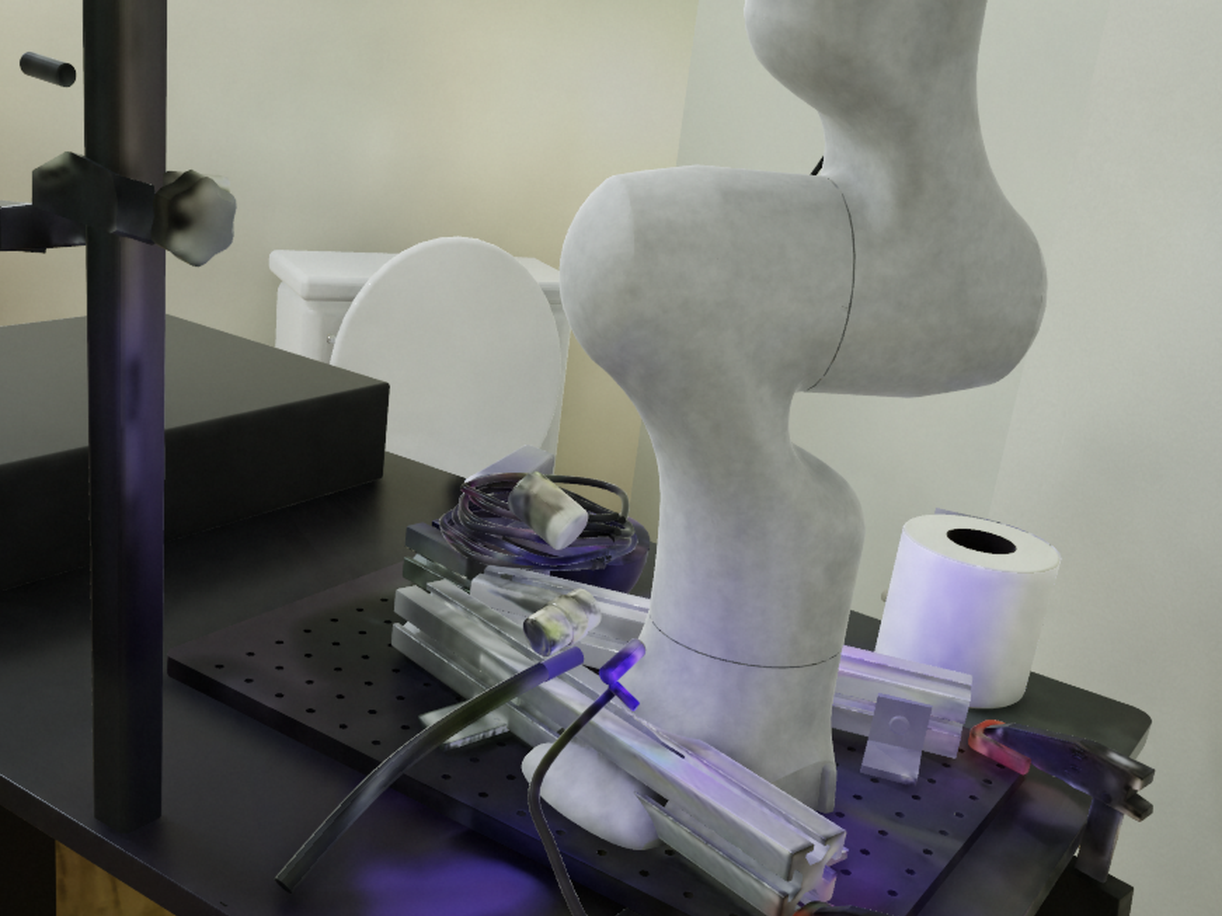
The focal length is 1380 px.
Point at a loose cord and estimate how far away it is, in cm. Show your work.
Location: (348, 817)
Edge pixels: (275, 880), (529, 666)
Size in pixels = √((529 - 275)² + (880 - 666)²) = 332 px
Actual size ≈ 17.3 cm
Distance from the camera = focal length · actual size / size in pixels = 1380 · 17.3 / 332 = 71.9 cm
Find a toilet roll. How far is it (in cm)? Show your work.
Location: (984, 617)
Edge pixels: (889, 588), (1040, 630)
Size in pixels = √((1040 - 889)² + (630 - 588)²) = 157 px
Actual size ≈ 10.2 cm
Distance from the camera = focal length · actual size / size in pixels = 1380 · 10.2 / 157 = 89.7 cm
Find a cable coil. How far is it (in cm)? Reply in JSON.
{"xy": [480, 501], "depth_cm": 92.3}
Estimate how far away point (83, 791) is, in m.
0.722
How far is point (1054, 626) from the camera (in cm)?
157.3
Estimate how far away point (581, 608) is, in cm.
74.0
